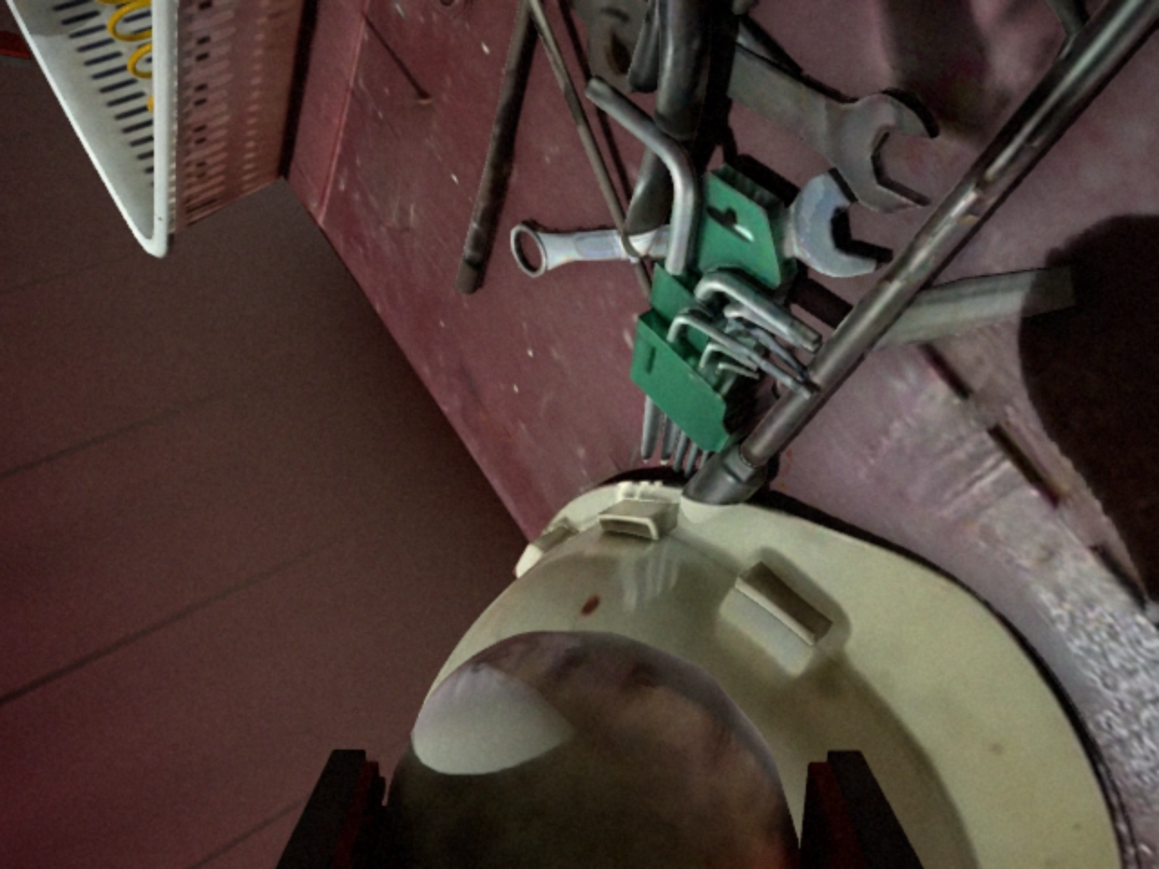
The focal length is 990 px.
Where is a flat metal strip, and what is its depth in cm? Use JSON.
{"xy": [967, 312], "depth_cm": 25.1}
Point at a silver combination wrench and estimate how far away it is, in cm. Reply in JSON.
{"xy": [810, 212], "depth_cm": 27.3}
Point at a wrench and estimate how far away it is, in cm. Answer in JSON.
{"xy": [828, 131], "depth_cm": 26.2}
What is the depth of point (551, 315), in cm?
41.8
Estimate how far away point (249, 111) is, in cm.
50.9
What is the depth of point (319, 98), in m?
0.517
